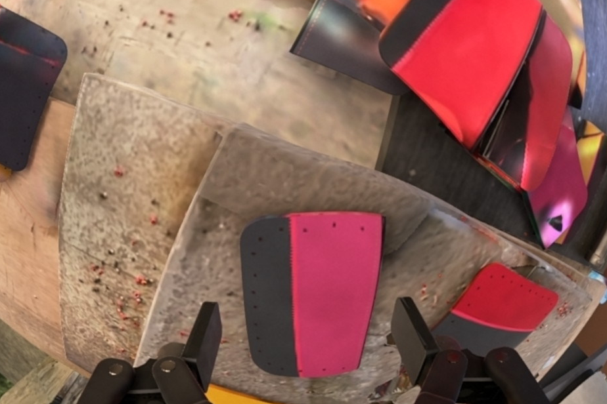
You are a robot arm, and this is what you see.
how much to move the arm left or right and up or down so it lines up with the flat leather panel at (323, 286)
0.009 m to the right, 0.004 m up.
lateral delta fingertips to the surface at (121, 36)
0.126 m to the left.
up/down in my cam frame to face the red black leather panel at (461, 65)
Up.
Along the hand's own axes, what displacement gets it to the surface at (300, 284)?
0.003 m to the left, 0.005 m up, 0.010 m forward.
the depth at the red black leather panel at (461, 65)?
0.125 m.
